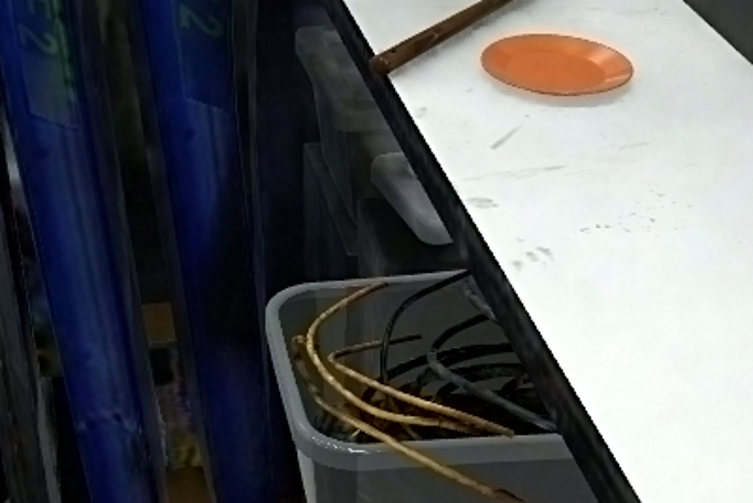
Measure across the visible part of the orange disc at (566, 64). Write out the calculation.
Physical size ≈ 9.9 cm
Edge pixels: (482, 64), (632, 64)
Size in the image = 632 − 482 = 150 px
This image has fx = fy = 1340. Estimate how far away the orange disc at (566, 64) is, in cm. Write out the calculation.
Distance from the camera = focal length × physical size ÷ size in the image = 1340 × 9.9 ÷ 150 = 88.4 cm
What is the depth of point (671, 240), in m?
0.705
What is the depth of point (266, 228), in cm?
162.3
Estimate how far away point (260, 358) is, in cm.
153.4
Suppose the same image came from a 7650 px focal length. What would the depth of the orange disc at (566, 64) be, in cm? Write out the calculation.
Distance from the camera = focal length × physical size ÷ size in the image = 7650 × 9.9 ÷ 150 = 504.9 cm
